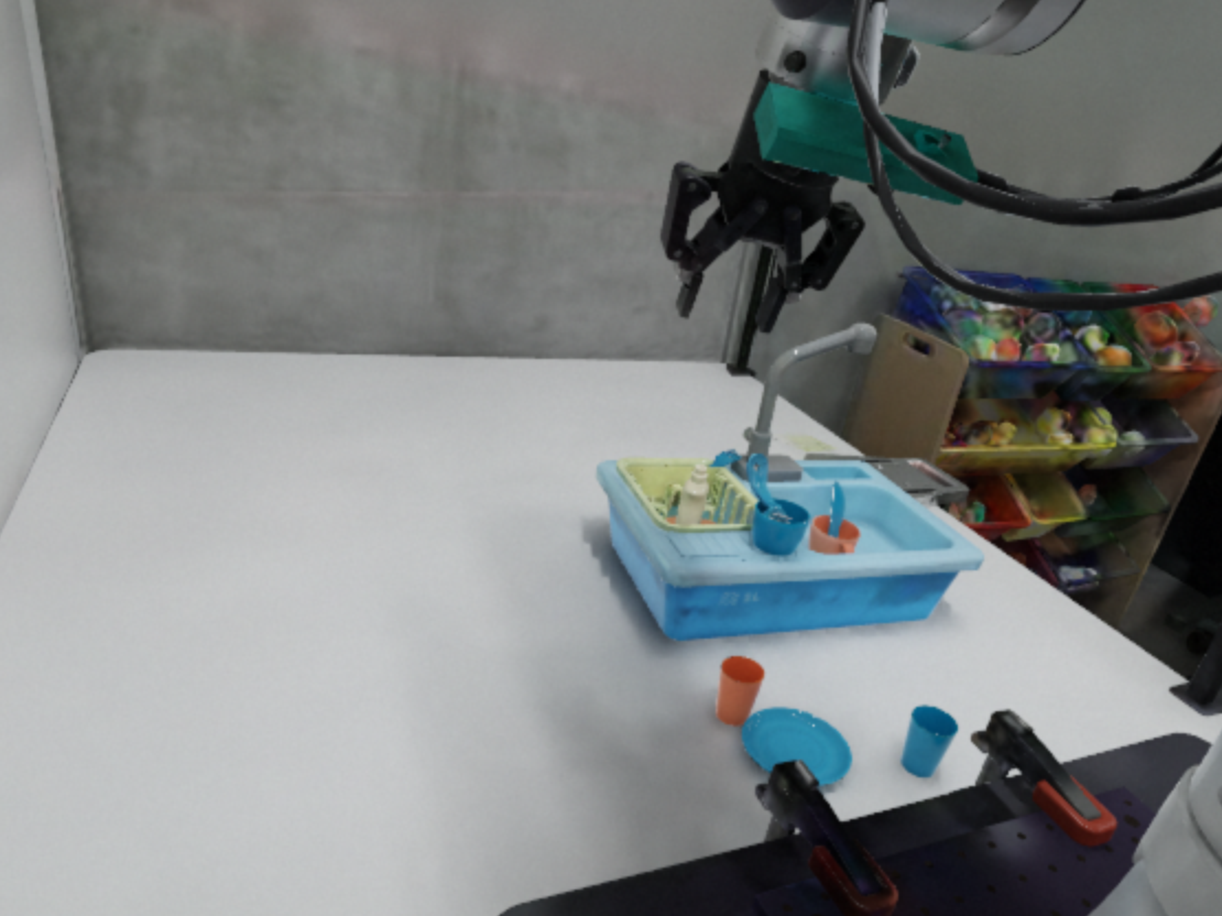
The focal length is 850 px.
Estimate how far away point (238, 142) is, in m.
1.331
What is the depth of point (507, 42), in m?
1.402
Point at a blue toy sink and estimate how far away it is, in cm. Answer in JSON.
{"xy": [690, 560], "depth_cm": 83.9}
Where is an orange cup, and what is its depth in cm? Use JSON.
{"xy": [729, 710], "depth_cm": 77.5}
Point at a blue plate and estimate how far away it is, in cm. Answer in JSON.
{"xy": [793, 734], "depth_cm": 78.1}
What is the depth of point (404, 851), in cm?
61.2
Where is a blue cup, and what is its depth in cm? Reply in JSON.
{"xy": [780, 542], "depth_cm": 85.6}
